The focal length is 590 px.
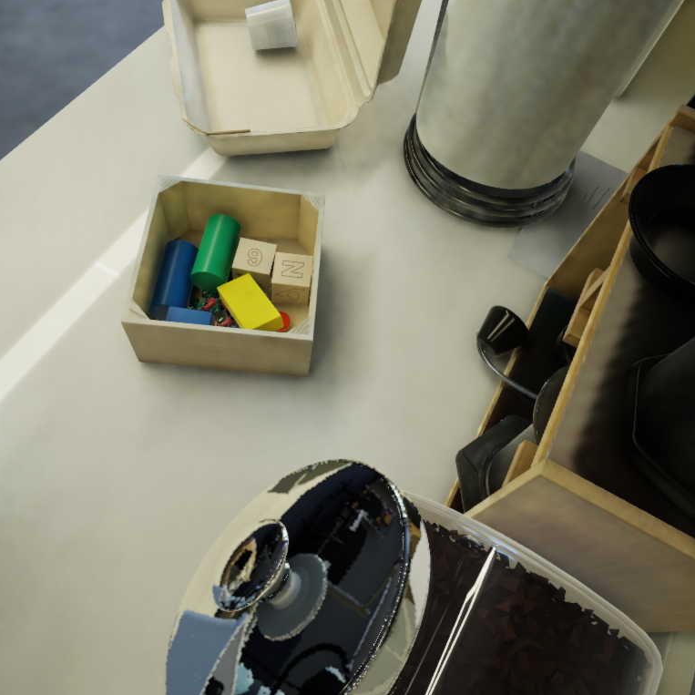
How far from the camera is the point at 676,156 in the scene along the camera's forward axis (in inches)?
13.37

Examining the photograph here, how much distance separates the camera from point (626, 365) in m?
0.273

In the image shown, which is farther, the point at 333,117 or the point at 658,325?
the point at 333,117

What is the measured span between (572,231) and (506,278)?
89 millimetres

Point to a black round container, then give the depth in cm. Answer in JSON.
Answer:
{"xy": [677, 190], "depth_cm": 30.3}

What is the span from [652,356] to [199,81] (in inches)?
19.47

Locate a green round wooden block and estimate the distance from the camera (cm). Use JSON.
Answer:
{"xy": [215, 270], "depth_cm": 44.9}

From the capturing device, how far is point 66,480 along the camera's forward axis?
0.407 m

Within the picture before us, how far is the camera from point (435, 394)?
468 mm

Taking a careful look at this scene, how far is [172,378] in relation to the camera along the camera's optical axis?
0.448 metres

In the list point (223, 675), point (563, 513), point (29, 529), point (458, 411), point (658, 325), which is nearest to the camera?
point (223, 675)

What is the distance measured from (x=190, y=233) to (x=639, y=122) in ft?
1.604

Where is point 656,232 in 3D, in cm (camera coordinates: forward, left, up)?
(31.2, -16.2, 6.0)

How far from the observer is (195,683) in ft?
0.767

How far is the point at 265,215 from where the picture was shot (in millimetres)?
484

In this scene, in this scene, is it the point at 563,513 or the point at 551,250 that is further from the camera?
the point at 551,250

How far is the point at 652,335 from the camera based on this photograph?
0.926ft

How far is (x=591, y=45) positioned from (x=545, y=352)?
0.722 ft

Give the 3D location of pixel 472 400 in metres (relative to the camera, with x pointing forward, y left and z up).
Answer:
(0.469, -0.099, -0.042)
